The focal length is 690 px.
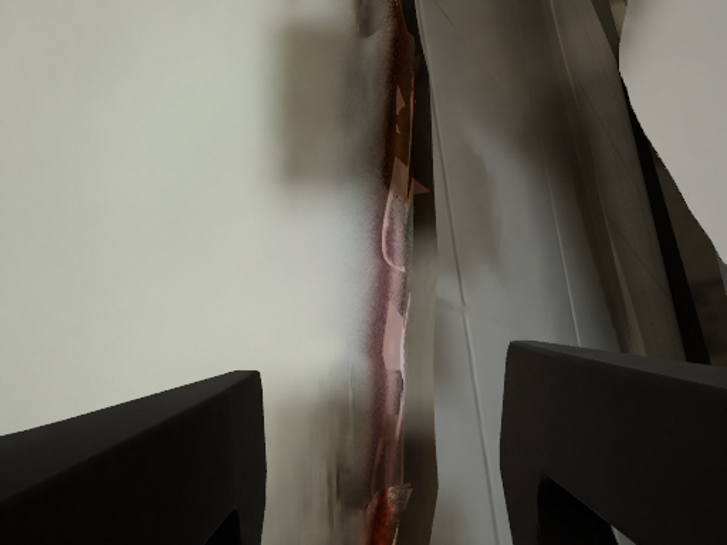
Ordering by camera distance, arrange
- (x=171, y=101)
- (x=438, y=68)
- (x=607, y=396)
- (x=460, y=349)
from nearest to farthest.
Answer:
(x=607, y=396) → (x=171, y=101) → (x=460, y=349) → (x=438, y=68)

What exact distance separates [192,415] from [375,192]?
80mm

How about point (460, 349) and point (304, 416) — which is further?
point (460, 349)

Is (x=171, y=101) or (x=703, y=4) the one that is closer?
(x=171, y=101)

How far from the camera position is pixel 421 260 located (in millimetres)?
136

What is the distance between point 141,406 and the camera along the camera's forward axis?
4.4 cm

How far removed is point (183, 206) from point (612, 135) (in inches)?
38.42

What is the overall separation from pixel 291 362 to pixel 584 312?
17.50 inches

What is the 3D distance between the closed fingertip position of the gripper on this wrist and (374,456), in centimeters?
4.2

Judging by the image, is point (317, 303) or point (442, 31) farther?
point (442, 31)

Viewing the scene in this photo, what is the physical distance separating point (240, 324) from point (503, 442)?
58 millimetres

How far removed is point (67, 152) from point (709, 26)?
0.422 metres

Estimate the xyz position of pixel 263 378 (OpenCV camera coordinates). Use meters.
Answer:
(-0.016, 0.017, 0.110)

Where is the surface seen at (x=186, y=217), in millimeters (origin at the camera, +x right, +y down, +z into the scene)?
(-31, -10, 123)

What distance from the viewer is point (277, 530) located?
10.2 cm

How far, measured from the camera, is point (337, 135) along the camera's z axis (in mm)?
123

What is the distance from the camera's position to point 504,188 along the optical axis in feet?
1.302

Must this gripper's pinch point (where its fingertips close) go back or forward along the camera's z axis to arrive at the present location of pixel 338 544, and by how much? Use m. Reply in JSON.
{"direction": "forward", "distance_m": 0.031}

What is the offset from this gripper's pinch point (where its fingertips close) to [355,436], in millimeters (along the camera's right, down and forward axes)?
(-3, 11, 37)

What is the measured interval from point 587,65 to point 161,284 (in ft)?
2.954

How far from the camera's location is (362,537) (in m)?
0.103

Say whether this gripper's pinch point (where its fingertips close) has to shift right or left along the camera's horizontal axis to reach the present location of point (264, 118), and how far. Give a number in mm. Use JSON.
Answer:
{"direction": "left", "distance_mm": 20}

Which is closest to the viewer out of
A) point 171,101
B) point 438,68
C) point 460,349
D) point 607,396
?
point 607,396

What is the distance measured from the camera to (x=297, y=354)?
0.360 ft

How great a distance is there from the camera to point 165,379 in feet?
0.384

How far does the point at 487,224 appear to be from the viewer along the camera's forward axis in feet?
1.151

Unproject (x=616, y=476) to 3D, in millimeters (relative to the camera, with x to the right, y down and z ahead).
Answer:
(15, 12, 40)
